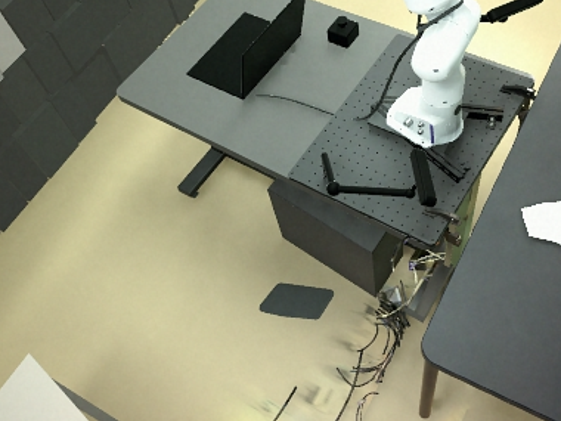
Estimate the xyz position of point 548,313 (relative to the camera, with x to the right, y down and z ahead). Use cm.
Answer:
(64.6, 24.9, 149.2)

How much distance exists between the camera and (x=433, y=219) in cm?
166.3

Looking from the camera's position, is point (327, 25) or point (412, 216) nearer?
point (412, 216)

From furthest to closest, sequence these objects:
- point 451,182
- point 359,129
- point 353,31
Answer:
1. point 353,31
2. point 359,129
3. point 451,182

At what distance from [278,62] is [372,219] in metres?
0.695

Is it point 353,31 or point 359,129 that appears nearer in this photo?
point 359,129

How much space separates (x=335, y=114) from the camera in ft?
6.270

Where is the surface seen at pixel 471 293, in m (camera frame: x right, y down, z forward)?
(0.478, 0.206, 1.550)

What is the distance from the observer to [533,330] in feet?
4.847

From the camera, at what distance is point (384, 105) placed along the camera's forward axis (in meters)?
1.861

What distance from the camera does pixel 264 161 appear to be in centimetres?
187.1

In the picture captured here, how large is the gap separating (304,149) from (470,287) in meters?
0.634

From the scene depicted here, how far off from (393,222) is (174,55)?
3.350ft

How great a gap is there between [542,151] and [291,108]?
29.77 inches

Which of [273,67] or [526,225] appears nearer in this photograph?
[526,225]

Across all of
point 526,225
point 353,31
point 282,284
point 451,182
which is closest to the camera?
point 526,225

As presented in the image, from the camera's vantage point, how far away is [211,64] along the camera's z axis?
6.962ft

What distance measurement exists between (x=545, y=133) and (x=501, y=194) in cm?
24.9

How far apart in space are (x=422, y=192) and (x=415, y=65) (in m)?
0.312

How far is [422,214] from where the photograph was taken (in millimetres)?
1676

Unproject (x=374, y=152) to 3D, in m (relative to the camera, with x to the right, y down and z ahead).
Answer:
(0.274, -0.168, 1.811)

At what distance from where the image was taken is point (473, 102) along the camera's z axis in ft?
6.082

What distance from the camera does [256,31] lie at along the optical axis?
2172 mm
